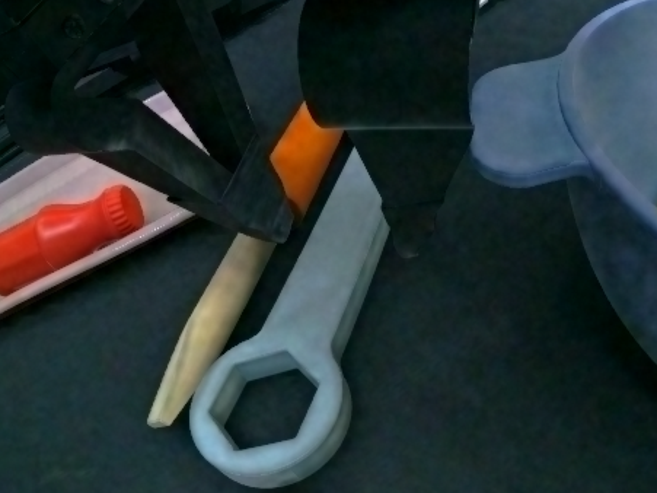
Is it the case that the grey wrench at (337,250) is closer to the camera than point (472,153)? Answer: nope
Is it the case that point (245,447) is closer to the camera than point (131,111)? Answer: nope
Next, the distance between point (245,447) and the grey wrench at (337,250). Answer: approx. 5.8 centimeters
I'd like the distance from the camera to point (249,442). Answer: approx. 11.0 centimeters
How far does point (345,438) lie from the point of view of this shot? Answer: approx. 10.5 centimeters
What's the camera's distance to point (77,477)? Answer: approx. 11.3 centimeters
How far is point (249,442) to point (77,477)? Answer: approx. 5.3 centimeters
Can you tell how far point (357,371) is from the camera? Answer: approx. 11.7 centimeters
